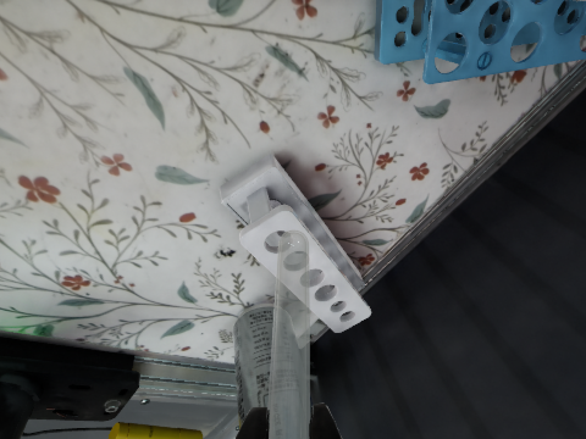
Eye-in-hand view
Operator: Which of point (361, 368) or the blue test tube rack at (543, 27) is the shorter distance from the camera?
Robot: the blue test tube rack at (543, 27)
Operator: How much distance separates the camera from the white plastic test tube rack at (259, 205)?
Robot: approximately 0.191 m
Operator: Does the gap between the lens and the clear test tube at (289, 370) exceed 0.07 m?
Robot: yes
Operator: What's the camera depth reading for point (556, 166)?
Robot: approximately 0.277 m
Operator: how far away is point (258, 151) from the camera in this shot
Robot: approximately 0.207 m
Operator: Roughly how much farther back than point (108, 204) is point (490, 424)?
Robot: approximately 0.032 m
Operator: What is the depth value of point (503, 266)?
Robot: approximately 0.279 m
